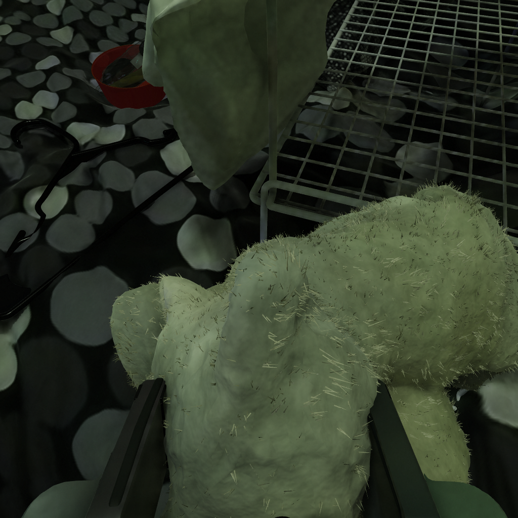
Prompt: The white wire rack located at [287, 186], left of the hand or right of it?
Response: right

Prompt: What's the straight-line gap from fingertip to the wire shelf located at [272, 24]? (Unit: cm)
Response: 20.6

Prompt: Up or down from the gripper's aim in the wrist cam: how far to the white wire rack located at [287, 186]? (Unit: cm) Use signs: + is down.
Response: -0.9

Prompt: How far does the hand need to go straight ahead to be even with the white wire rack located at [287, 186]? (Unit: cm)
Response: 21.8

